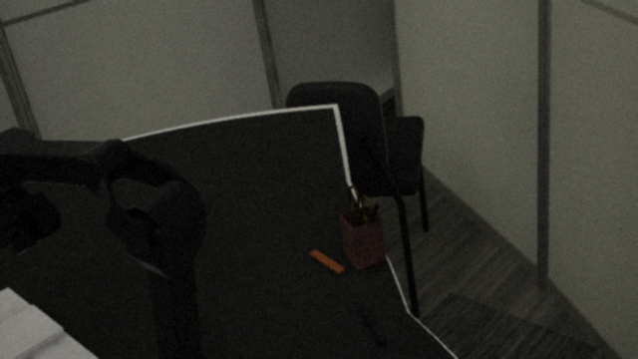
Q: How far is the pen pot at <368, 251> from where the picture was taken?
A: approximately 1.27 m
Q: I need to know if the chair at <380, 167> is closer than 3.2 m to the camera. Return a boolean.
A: true
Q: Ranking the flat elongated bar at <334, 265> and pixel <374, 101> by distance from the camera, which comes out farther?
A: pixel <374, 101>
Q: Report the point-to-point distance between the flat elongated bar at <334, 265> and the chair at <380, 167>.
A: approximately 0.85 m
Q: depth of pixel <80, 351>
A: approximately 1.17 m
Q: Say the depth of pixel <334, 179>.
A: approximately 1.57 m
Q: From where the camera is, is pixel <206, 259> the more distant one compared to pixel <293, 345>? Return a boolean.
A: true
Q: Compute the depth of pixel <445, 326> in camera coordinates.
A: approximately 2.25 m
